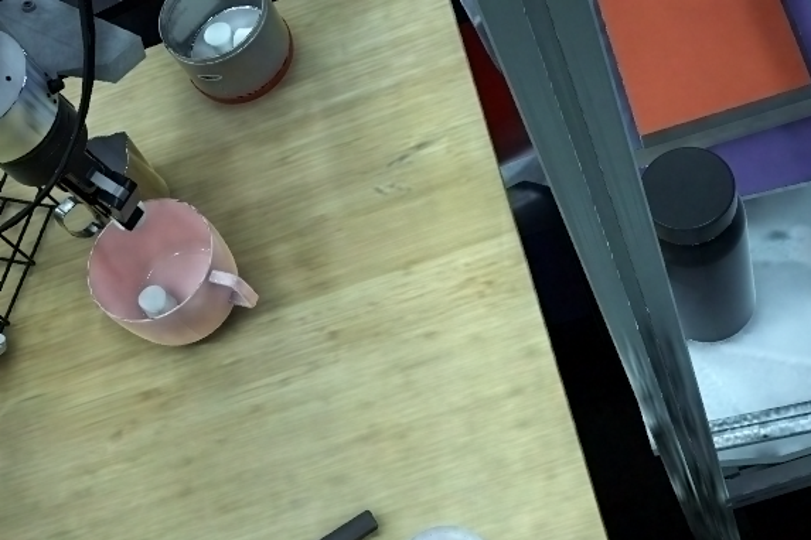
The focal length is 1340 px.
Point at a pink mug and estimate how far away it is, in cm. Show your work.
Pixel: (210, 277)
Edge pixels: (105, 312), (222, 238)
Apparent size = √((222 - 105)² + (312 - 238)²) = 138 px
Actual size ≈ 12.9 cm
Distance from the camera = focal length × actual size / apparent size = 1340 × 12.9 / 138 = 125.3 cm
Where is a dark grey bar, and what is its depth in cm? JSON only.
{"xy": [354, 530], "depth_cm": 115.2}
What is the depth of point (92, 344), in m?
1.31
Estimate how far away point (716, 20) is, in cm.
117.8
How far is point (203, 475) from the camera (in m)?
1.23
